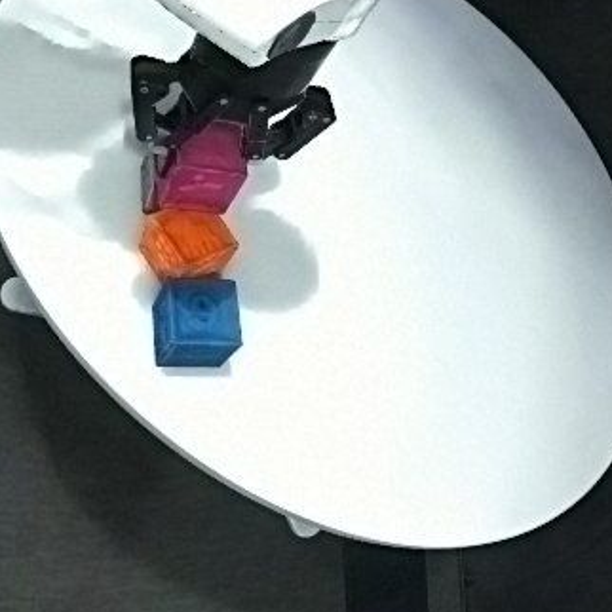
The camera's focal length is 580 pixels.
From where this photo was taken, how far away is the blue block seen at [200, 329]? About 41.2cm.
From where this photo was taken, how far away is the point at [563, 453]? About 61.5cm.
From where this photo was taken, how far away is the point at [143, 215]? About 49.0cm.
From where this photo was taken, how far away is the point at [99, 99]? About 52.4cm.
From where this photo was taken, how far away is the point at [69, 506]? About 101.2cm.
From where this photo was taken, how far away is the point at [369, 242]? About 59.5cm.
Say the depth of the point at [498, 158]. About 78.3cm.
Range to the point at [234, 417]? About 45.1cm.
